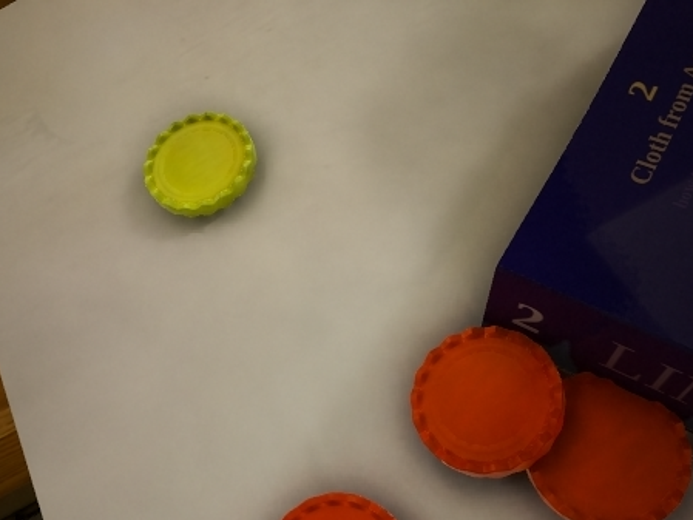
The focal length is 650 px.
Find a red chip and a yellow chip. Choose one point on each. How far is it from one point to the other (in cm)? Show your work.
Red chip: pixel (642, 460), depth ≈ 13.1 cm
Yellow chip: pixel (210, 162), depth ≈ 18.2 cm
Gap in the image plane ≈ 11.9 cm
Depth gap = 18.2 - 13.1 = 5.1 cm
Distance = sqrt(gap in the image plane^2 + depth gap^2) = sqrt(11.9^2 + 5.1^2) = 12.9 cm
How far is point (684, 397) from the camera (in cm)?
12.7
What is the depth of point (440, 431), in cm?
13.8
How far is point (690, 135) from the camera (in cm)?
13.1
